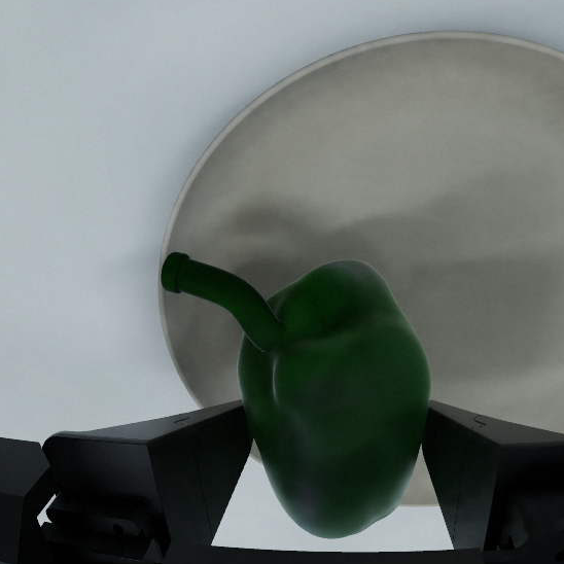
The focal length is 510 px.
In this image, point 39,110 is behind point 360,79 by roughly 1.3 in.
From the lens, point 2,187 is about 8.2 in away.
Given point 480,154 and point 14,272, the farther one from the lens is point 14,272.
